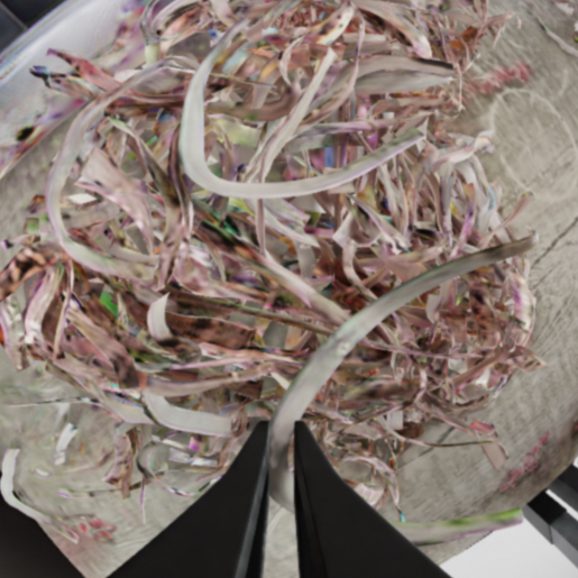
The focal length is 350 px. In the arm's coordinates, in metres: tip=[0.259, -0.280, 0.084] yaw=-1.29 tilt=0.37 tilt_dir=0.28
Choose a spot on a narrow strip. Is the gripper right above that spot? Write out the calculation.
Narrow strip: pixel (295, 118)
Going straight down, the gripper lands at: (282, 376)
Offset right in the picture ≈ 0.006 m
Offset up in the picture ≈ 0.118 m
Picture right, in the arm's axes = (cos(yaw), sin(yaw)) = (cos(-1.29), sin(-1.29)) = (0.277, -0.961)
Picture up, in the arm's axes = (-sin(yaw), cos(yaw)) = (0.961, 0.277)
Move = offset right × picture right + offset up × picture up = 0.006 × (0.277, -0.961) + 0.118 × (0.961, 0.277) = (0.115, 0.027) m
Goal = tip + move = (0.259, -0.280) + (0.115, 0.027) = (0.374, -0.253) m
Distance to move = √(0.115² + 0.027²) = 0.118 m
Lined up (within 0.02 m)? 0.118 ≥ 0.02, so no
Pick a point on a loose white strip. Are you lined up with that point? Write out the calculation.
Loose white strip: pixel (52, 523)
Going straight down, the gripper lands at: (282, 376)
Offset right in the picture ≈ -0.247 m
Offset up in the picture ≈ -0.202 m
Picture right, in the arm's axes = (cos(yaw), sin(yaw)) = (cos(-1.29), sin(-1.29)) = (0.277, -0.961)
Picture up, in the arm's axes = (-sin(yaw), cos(yaw)) = (0.961, 0.277)
Move = offset right × picture right + offset up × picture up = -0.247 × (0.277, -0.961) + (-0.202) × (0.961, 0.277) = (-0.263, 0.181) m
Goal = tip + move = (0.259, -0.280) + (-0.263, 0.181) = (-0.004, -0.099) m
Distance to move = √((-0.263)² + 0.181²) = 0.319 m
Lined up (within 0.02 m)? 0.319 ≥ 0.02, so no
